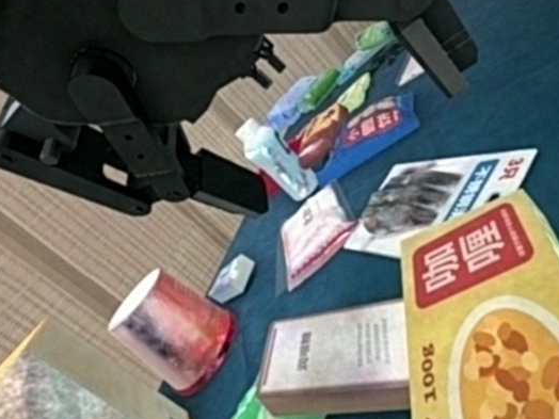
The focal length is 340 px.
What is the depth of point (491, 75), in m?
0.432
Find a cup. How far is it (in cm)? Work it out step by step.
Location: (176, 334)
Edges: (129, 296), (213, 359)
Size in the image = √((213 - 129)² + (359 - 296)²) = 105 px
Actual size ≈ 13.5 cm
Depth = focal length · actual size / size in the image = 340 · 13.5 / 105 = 43.7 cm
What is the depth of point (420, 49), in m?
0.092
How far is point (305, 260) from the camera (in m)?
0.410
